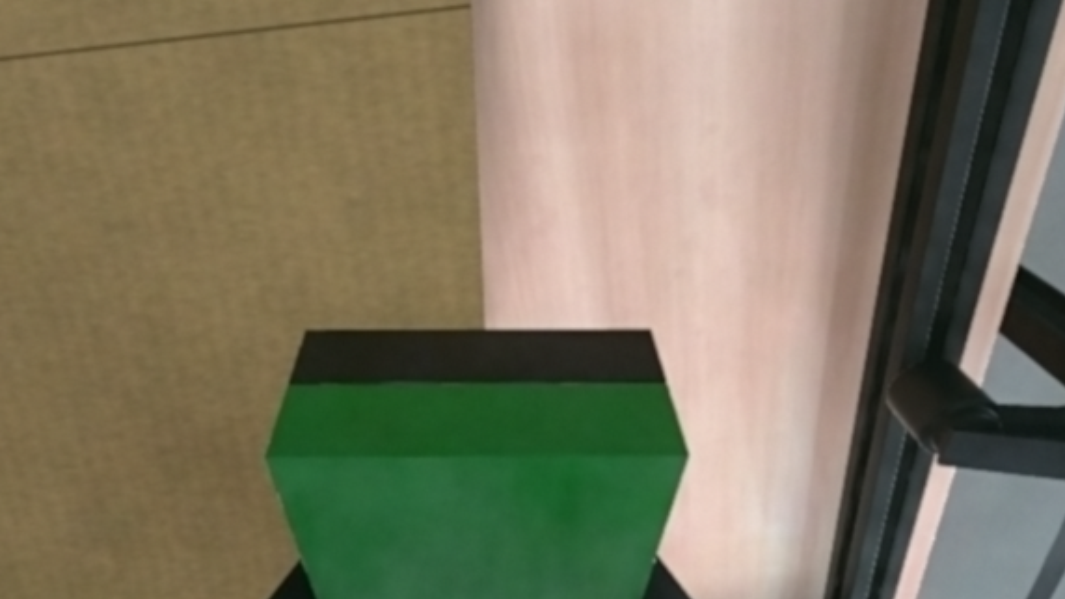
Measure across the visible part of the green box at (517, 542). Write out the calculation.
Actual span ≈ 4.2 cm
Endpoints: (296, 542), (660, 542)
Span in the image = 660 - 296 = 364 px
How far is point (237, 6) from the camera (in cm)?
14.4
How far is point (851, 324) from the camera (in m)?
0.220
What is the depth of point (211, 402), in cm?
16.6
